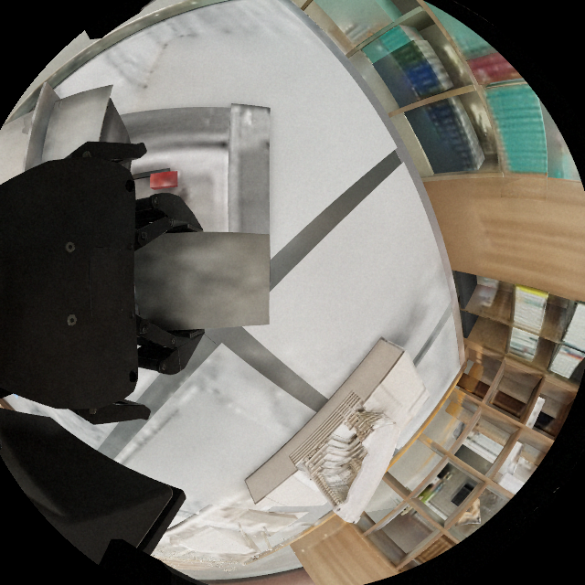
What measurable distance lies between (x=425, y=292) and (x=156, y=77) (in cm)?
83.8

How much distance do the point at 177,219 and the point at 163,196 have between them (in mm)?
18

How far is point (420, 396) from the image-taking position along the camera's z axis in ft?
1.981

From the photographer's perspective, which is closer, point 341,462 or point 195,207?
point 195,207

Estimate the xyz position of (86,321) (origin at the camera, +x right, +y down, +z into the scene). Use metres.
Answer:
(-0.054, 0.008, 0.043)

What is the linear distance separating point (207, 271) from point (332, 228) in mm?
336

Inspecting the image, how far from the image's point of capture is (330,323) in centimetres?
47.7

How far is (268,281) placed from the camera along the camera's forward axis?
159 mm

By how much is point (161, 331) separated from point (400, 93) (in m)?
1.434

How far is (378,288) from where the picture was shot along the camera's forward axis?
52.1cm

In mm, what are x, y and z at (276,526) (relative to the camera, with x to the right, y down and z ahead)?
(-66, 971, 605)

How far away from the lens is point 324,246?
42.9cm

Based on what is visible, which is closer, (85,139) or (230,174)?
(85,139)

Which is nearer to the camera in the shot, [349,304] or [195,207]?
[195,207]

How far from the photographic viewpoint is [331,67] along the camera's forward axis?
1.110 feet

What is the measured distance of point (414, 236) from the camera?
1.795ft

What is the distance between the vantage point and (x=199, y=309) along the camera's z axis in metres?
0.143
